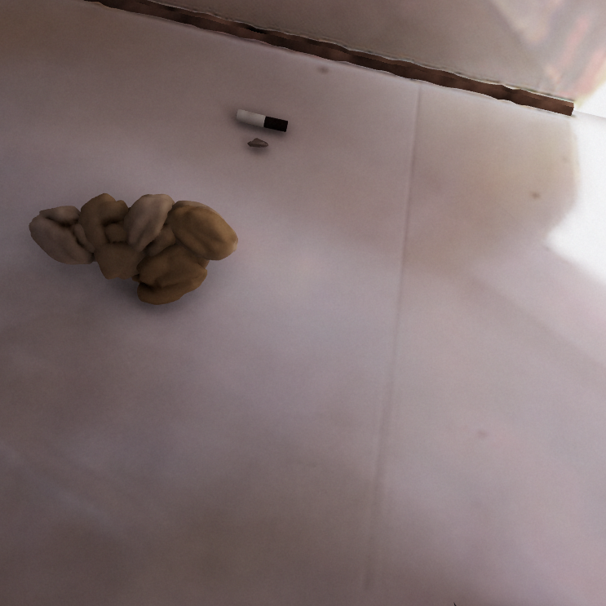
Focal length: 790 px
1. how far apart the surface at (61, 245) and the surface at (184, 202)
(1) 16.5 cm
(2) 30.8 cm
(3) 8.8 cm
3
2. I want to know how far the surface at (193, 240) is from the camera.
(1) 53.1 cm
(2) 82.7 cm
1
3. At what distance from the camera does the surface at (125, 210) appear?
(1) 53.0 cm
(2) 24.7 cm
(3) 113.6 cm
1
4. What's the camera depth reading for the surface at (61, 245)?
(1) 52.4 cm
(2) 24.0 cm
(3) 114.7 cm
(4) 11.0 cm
1
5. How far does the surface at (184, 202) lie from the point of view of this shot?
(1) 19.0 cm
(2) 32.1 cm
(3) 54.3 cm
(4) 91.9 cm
3
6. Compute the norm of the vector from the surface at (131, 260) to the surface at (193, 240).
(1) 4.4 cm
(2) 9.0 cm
1
